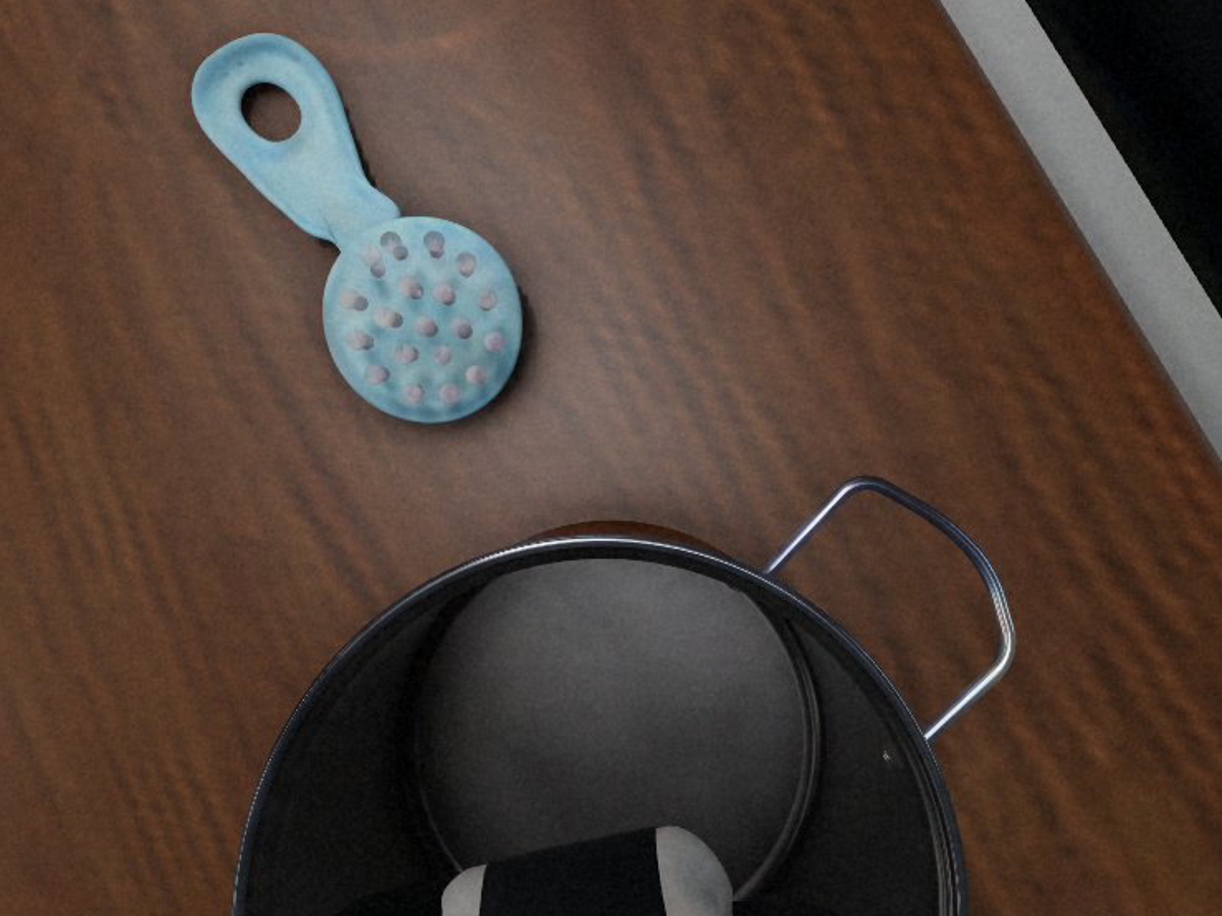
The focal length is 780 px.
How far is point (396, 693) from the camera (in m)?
0.16
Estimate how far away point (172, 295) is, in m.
0.18
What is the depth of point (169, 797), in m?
0.17
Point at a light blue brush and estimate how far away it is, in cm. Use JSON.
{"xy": [443, 301], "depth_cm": 15.3}
